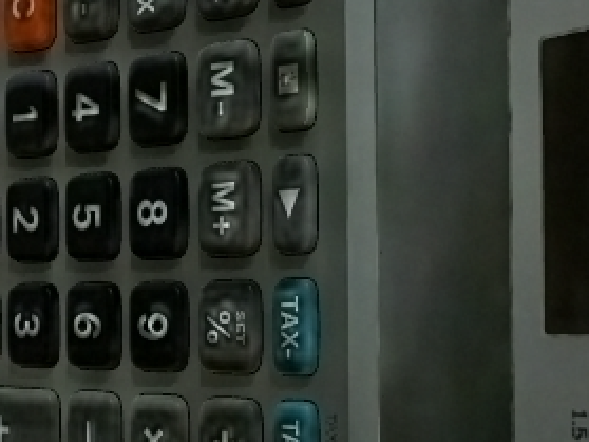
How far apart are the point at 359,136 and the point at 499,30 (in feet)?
0.088

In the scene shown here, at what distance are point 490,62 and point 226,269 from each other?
5.4 centimetres

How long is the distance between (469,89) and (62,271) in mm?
82

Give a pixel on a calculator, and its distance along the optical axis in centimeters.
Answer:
[366,113], 15.0 centimeters

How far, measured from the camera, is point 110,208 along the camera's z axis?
0.176m

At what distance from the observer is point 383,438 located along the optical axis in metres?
0.144

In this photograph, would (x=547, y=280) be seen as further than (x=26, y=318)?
No

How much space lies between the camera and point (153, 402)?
168mm

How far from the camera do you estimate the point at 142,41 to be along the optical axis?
17.6 cm

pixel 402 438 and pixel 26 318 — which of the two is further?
pixel 26 318

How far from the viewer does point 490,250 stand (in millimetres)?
132

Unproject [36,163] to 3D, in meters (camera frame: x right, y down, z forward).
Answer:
(-0.043, -0.009, 0.189)

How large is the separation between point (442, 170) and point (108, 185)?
0.062 m

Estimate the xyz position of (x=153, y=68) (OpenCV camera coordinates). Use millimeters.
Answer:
(-21, -23, 172)

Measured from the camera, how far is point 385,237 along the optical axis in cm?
14.6

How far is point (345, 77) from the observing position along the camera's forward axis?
0.503ft

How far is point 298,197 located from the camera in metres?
0.154
